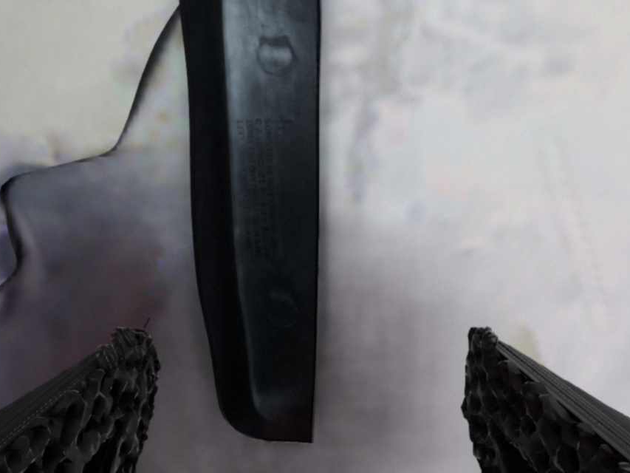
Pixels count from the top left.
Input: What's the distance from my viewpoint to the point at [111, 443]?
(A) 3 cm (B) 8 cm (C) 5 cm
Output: B
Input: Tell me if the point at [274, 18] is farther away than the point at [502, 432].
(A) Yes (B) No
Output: A
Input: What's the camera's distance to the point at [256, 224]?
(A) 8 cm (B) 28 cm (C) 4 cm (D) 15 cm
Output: D
